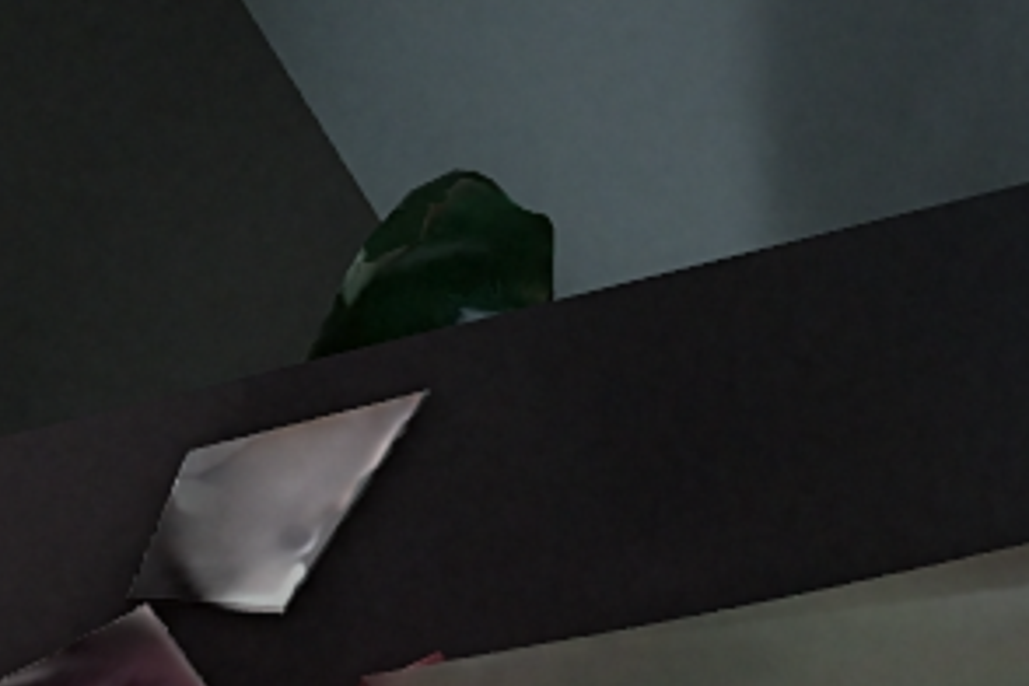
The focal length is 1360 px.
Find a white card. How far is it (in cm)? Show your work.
Position in the image: (250, 551)
Edges: (205, 448), (335, 535)
Apparent span = √((335 - 205)² + (535 - 448)²) = 156 px
Real span ≈ 5.4 cm
Depth = focal length × real span / apparent span = 1360 × 5.4 / 156 = 47.1 cm
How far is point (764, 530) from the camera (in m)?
0.49
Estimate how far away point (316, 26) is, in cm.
169.8
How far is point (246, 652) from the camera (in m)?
0.42
